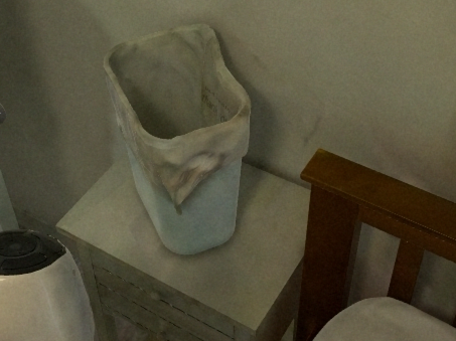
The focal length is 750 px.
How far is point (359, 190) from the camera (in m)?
1.072
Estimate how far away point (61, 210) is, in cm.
202.0
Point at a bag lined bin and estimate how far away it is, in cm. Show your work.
Pixel: (192, 120)
Endpoints: (160, 31), (222, 243)
Size in pixels = √((222 - 160)² + (243 - 31)²) = 221 px
Physical size ≈ 36.8 cm
Distance = focal length × physical size / size in pixels = 750 × 36.8 / 221 = 124.9 cm
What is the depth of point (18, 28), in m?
1.618
